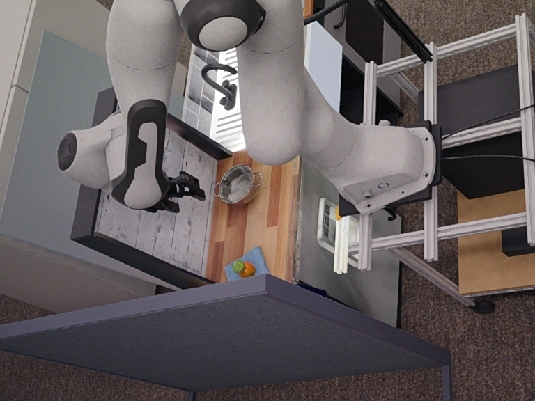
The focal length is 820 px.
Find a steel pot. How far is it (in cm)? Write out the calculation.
Location: (237, 186)
Edge pixels: (227, 203), (249, 167)
Apparent span = √((249 − 227)² + (203 − 167)²) = 42 px
True span ≈ 9.7 cm
Distance = focal length × true span ÷ apparent span = 820 × 9.7 ÷ 42 = 189.4 cm
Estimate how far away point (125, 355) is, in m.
1.974
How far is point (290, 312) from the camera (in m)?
1.554
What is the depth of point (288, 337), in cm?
176.0
